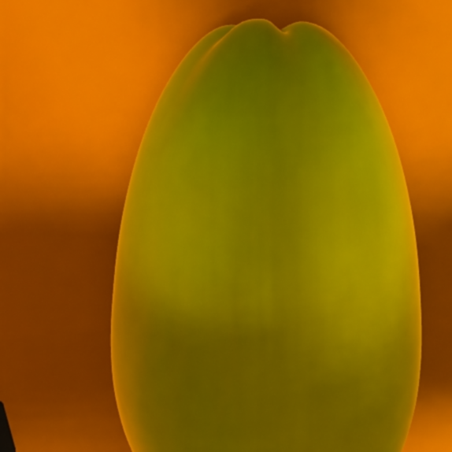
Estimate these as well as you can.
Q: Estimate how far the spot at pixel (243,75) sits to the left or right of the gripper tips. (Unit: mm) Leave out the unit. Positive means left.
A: 1
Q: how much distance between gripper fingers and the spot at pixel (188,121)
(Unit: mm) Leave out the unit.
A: 55
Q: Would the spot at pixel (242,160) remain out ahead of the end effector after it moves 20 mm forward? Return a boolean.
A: false
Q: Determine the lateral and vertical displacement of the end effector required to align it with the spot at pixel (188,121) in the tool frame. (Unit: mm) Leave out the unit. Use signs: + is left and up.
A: 10, 52
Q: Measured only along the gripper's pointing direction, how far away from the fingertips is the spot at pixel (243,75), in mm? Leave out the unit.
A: 16
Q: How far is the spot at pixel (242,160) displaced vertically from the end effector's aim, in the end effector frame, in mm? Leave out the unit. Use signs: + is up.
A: 48
